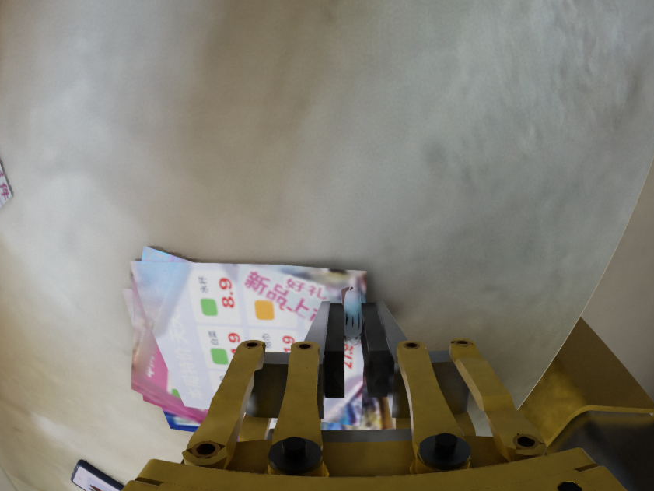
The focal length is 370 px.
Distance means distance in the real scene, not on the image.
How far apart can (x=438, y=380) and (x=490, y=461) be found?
5.4 centimetres

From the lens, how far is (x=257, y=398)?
12.0 centimetres

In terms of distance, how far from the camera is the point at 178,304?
0.21 metres

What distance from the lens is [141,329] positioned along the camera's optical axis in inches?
8.87

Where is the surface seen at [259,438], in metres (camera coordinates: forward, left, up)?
(0.109, 0.023, -0.063)

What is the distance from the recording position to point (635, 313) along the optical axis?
104.0 centimetres

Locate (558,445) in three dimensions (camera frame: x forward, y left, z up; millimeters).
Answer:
(252, -207, -181)

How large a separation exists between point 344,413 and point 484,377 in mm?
162

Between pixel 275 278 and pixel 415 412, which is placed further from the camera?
pixel 275 278

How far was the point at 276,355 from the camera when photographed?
4.92 inches

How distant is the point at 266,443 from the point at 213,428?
0.040 feet

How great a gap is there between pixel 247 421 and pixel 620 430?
0.33 meters

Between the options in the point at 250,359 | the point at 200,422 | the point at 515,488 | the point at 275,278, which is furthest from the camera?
the point at 200,422

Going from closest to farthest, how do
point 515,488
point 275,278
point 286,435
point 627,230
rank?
point 515,488, point 286,435, point 275,278, point 627,230

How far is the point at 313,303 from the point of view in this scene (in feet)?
0.67

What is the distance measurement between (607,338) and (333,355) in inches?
57.52

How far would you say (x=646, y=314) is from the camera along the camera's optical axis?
3.416ft

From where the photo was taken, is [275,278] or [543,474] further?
[275,278]

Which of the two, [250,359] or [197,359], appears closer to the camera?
[250,359]

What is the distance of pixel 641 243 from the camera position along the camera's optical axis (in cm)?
93.7

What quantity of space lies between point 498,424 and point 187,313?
0.19m

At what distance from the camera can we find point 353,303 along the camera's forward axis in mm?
187

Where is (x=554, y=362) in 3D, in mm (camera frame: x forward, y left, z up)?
(302, -222, -116)
